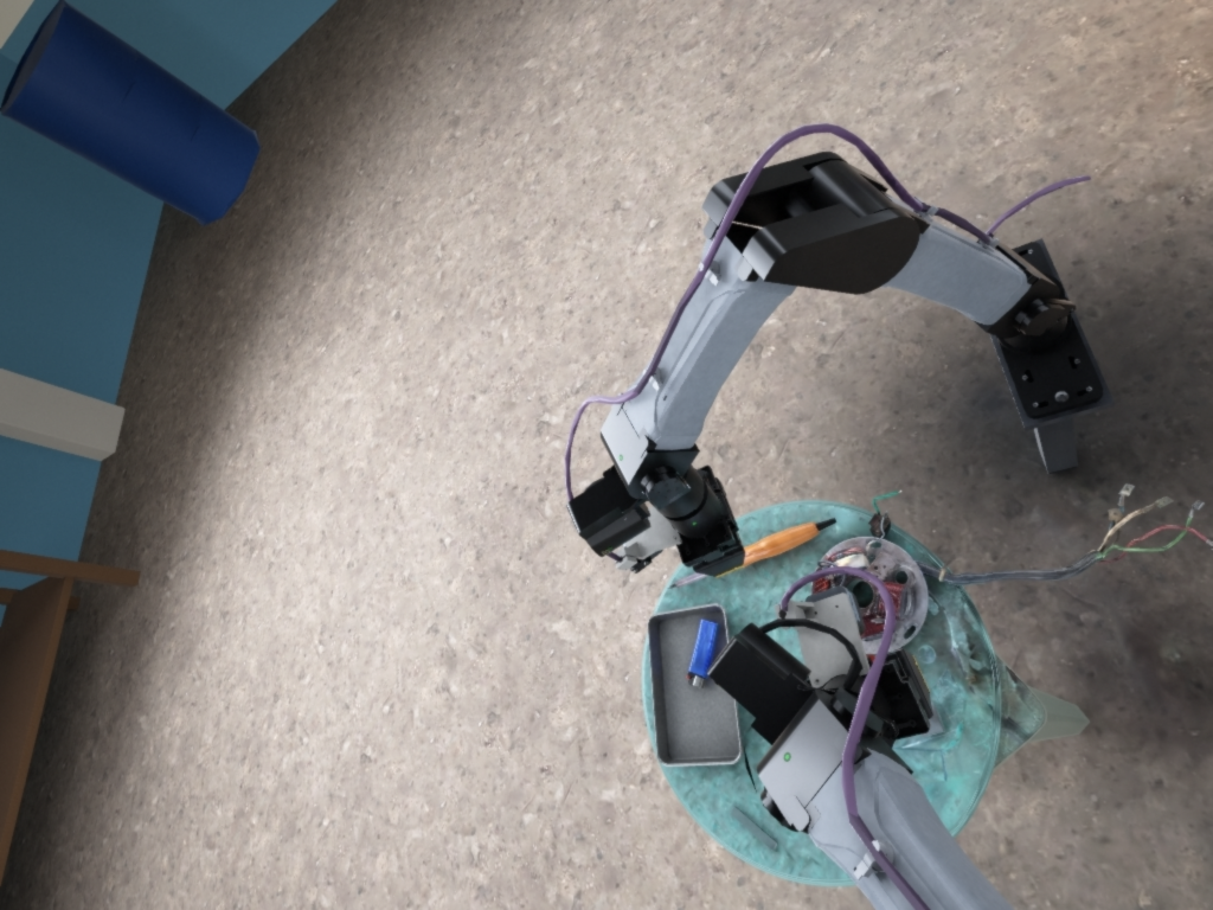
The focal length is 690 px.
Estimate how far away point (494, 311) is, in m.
2.068
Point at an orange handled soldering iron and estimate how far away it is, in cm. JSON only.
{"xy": [790, 534], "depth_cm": 82.9}
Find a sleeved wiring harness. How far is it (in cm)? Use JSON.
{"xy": [1095, 557], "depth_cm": 67.4}
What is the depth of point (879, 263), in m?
0.488
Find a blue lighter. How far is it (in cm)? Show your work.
Pixel: (711, 634)
Endpoints: (694, 685), (711, 622)
Span in pixels = sqrt((711 - 694)^2 + (685 - 622)^2) = 65 px
Real span: about 8.0 cm
Depth = focal length * real span / span in pixels = 690 * 8.0 / 65 = 84.9 cm
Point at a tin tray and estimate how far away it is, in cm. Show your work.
Pixel: (688, 712)
Endpoints: (686, 608), (701, 765)
Span in pixels = sqrt((701 - 686)^2 + (765 - 608)^2) = 158 px
Real span: about 18.5 cm
Depth = focal length * real span / span in pixels = 690 * 18.5 / 158 = 80.8 cm
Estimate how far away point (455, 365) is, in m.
2.096
